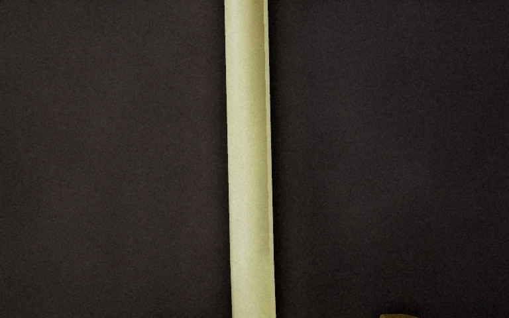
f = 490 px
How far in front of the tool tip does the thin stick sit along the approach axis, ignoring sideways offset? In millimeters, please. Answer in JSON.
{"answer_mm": 12}
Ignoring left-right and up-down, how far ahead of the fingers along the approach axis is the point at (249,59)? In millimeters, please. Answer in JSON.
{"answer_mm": 21}
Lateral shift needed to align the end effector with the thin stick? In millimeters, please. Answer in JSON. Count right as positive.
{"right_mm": -5}
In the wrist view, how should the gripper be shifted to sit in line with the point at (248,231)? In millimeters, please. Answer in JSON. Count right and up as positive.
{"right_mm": -5, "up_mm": 19}
